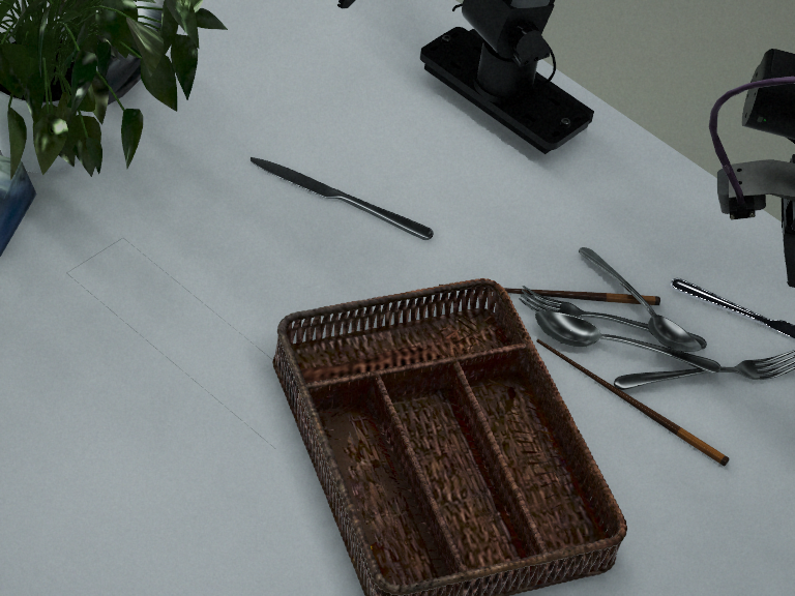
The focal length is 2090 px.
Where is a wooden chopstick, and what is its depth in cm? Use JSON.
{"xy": [663, 419], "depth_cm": 203.0}
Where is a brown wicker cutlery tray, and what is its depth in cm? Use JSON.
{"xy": [474, 493], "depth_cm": 194.8}
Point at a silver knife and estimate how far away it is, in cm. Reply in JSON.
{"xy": [701, 294], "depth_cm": 215.3}
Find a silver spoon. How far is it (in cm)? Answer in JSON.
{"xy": [676, 338], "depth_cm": 209.9}
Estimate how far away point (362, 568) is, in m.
1.856
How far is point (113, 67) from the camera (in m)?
2.222
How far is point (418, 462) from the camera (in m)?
1.914
